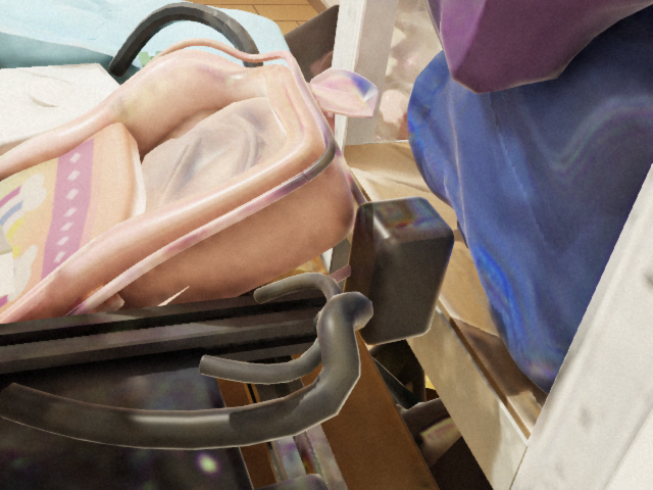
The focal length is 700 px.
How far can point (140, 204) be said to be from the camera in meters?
0.34

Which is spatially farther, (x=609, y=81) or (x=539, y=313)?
(x=539, y=313)

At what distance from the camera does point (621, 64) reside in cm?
22.2

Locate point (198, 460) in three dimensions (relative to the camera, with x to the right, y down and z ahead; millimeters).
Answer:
(-44, 74, 238)

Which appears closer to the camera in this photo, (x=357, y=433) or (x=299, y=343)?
(x=299, y=343)

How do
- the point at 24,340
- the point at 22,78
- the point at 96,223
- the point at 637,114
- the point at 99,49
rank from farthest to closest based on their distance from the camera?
the point at 99,49 > the point at 22,78 > the point at 96,223 > the point at 24,340 > the point at 637,114

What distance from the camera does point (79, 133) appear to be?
0.38 m

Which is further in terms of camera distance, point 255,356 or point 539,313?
point 255,356

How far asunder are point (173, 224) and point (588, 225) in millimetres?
153

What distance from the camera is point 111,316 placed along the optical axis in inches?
10.73

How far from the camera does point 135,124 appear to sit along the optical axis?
1.281ft

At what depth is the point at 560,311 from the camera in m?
0.25

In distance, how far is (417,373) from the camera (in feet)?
3.49

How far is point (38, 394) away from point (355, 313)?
10.6cm

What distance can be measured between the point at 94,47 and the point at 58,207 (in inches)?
8.30

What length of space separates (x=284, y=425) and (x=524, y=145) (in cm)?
13.9

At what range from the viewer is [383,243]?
10.79 inches

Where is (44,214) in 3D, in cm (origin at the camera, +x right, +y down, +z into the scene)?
(-14.1, -1.5, 34.7)

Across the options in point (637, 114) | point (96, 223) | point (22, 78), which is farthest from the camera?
point (22, 78)

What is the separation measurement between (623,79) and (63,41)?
0.42 metres

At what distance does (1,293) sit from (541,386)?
0.20 meters

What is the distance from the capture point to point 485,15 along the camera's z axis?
218 millimetres

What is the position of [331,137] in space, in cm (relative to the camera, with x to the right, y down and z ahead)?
(0.2, -4.4, 28.3)
